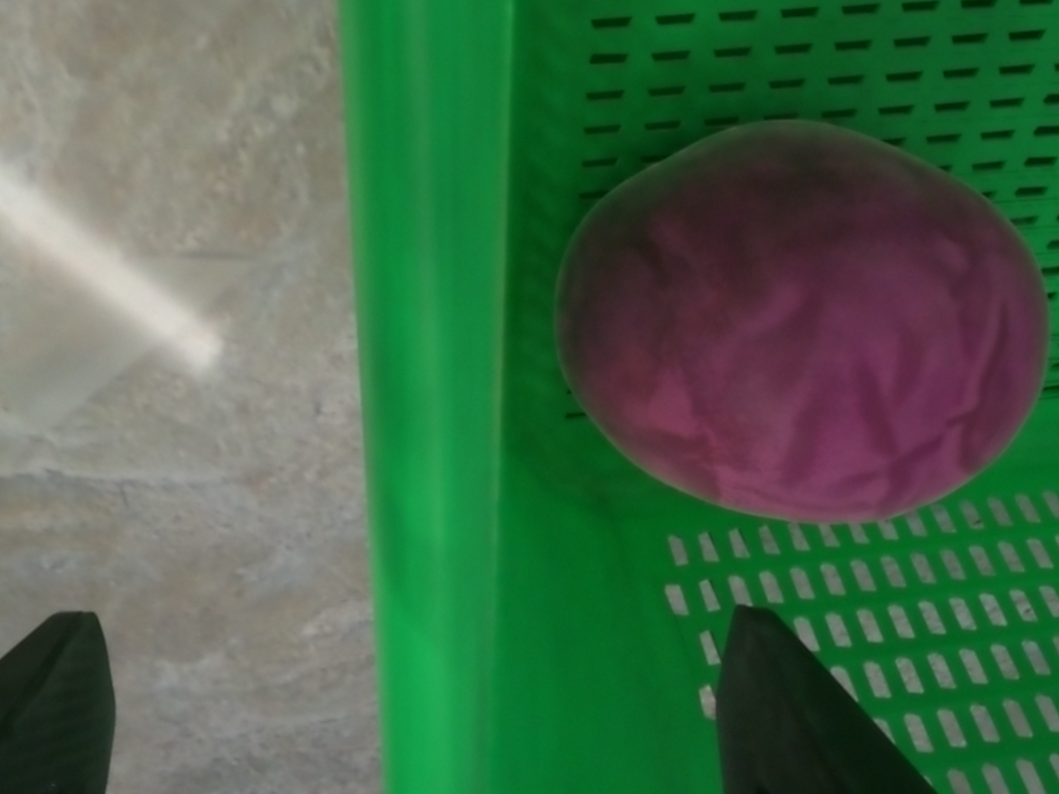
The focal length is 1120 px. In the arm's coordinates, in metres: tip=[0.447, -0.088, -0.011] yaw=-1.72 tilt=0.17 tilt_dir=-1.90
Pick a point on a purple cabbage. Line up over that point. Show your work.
Purple cabbage: pixel (792, 387)
Where the gripper would land: (377, 466)
Error right in the image ~ 0.061 m
Error up in the image ~ -0.015 m, after correcting for the viewing angle (in raw pixels, the point is above the landing spot)
Image right, in the arm's axes = (cos(yaw), sin(yaw)) = (cos(-1.72), sin(-1.72)) = (-0.149, -0.989)
Image up, in the arm's axes = (-sin(yaw), cos(yaw)) = (0.989, -0.149)
Move = error right * image right + error up * image up = 0.061 * (-0.149, -0.989) + (-0.015) * (0.989, -0.149) = (-0.024, -0.058) m
New position = tip + move = (0.447, -0.088) + (-0.024, -0.058) = (0.423, -0.146) m
Length of the move = sqrt((-0.024)**2 + (-0.058)**2) = 0.063 m
Lined up before the move (within 0.02 m)? 0.063 >= 0.02, so no
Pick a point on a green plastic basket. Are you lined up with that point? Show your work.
Green plastic basket: pixel (526, 650)
Where the gripper would land: (377, 466)
Error right in the image ~ 0.028 m
Error up in the image ~ -0.087 m
Image right, in the arm's axes = (cos(yaw), sin(yaw)) = (cos(-1.72), sin(-1.72)) = (-0.149, -0.989)
Image up, in the arm's axes = (-sin(yaw), cos(yaw)) = (0.989, -0.149)
Move = error right * image right + error up * image up = 0.028 * (-0.149, -0.989) + (-0.087) * (0.989, -0.149) = (-0.090, -0.015) m
New position = tip + move = (0.447, -0.088) + (-0.090, -0.015) = (0.357, -0.103) m
Length of the move = sqrt((-0.090)**2 + (-0.015)**2) = 0.091 m
Lined up (within 0.02 m)? 0.091 >= 0.02, so no
